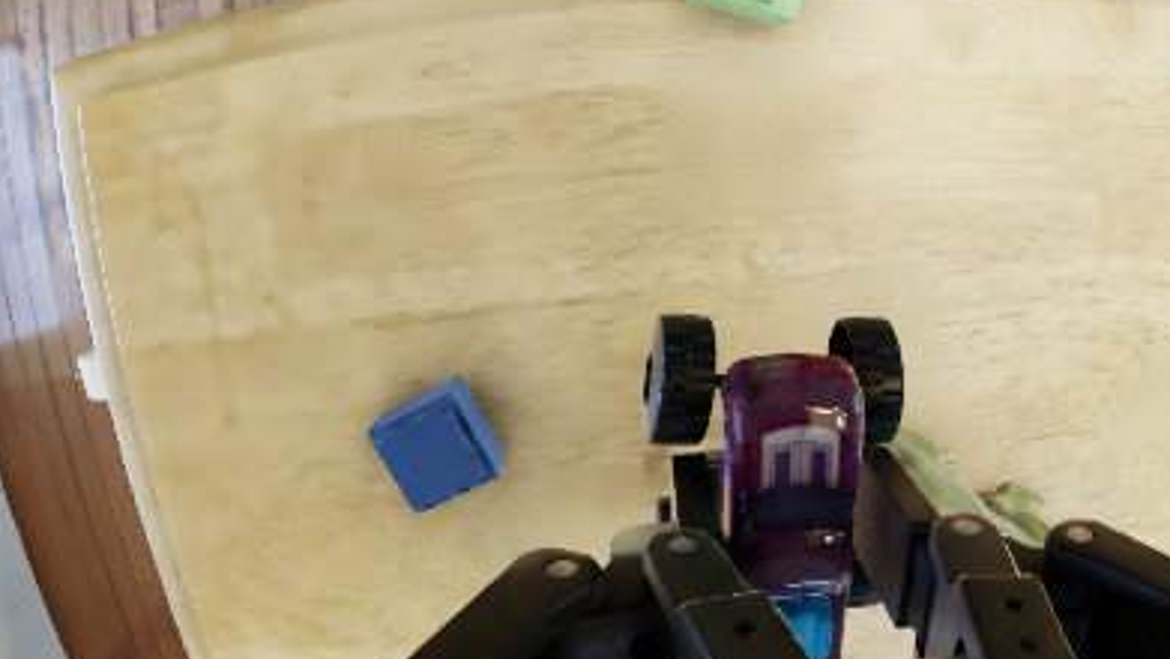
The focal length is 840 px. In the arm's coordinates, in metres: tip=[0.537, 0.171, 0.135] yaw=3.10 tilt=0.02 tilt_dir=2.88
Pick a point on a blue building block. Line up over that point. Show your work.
Blue building block: pixel (420, 444)
Spot straight below the gripper: (713, 355)
Offset right in the picture ≈ -0.093 m
Offset up in the picture ≈ -0.018 m
Picture right, in the arm's axes = (cos(yaw), sin(yaw)) = (cos(3.10), sin(3.10)) = (-0.999, 0.042)
Picture up, in the arm's axes = (-sin(yaw), cos(yaw)) = (-0.042, -0.999)
Move = offset right × picture right + offset up × picture up = -0.093 × (-0.999, 0.042) + (-0.018) × (-0.042, -0.999) = (0.094, 0.014) m
New position = tip + move = (0.537, 0.171) + (0.094, 0.014) = (0.631, 0.185) m
Distance to move = √(0.094² + 0.014²) = 0.095 m
Already lined up (within 0.02 m)? 0.095 ≥ 0.02, so no
